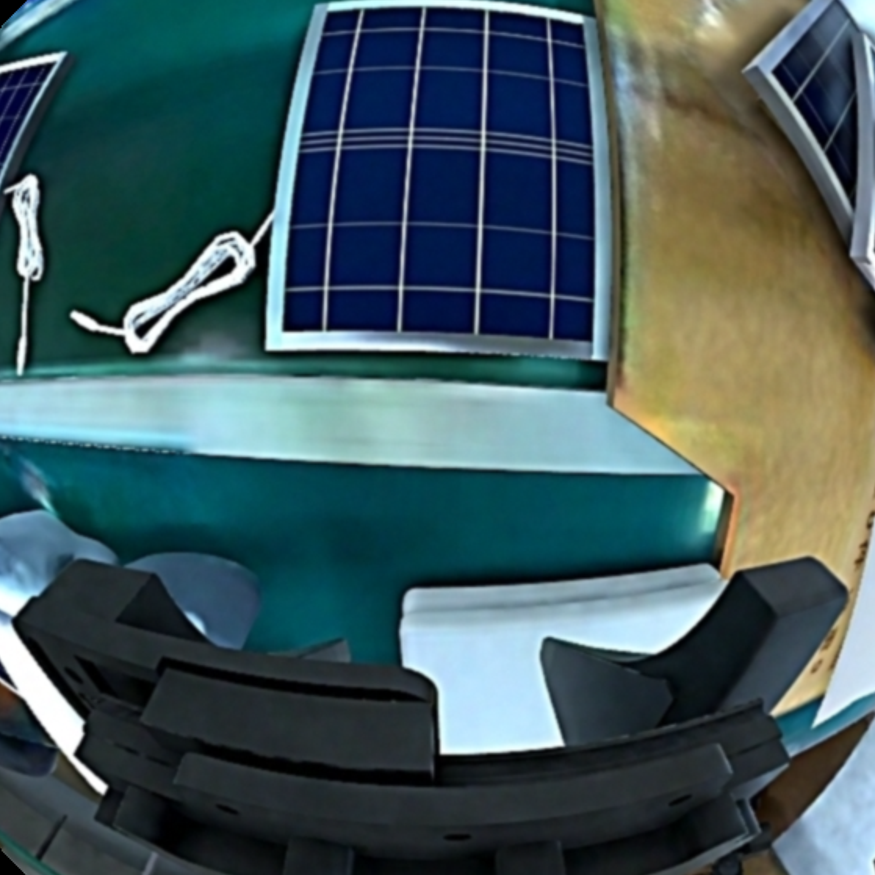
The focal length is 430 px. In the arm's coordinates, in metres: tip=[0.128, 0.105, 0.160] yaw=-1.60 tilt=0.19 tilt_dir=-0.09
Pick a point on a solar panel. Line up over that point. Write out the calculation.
Solar panel: pixel (462, 113)
Going straight down, the gripper lands at: (442, 563)
Offset right in the image ≈ 0.006 m
Offset up in the image ≈ 0.234 m
Image right, in the arm's axes = (cos(yaw), sin(yaw)) = (cos(-1.60), sin(-1.60)) = (-0.029, -1.000)
Image up, in the arm's axes = (-sin(yaw), cos(yaw)) = (1.000, -0.029)
Move = offset right · image right + offset up · image up = 0.006 · (-0.029, -1.000) + 0.234 · (1.000, -0.029) = (0.234, -0.013) m
Goal = tip + move = (0.128, 0.105) + (0.234, -0.013) = (0.362, 0.092) m
Length of the move = √(0.234² + (-0.013)²) = 0.234 m
Already lined up (within 0.02 m)? 0.234 ≥ 0.02, so no
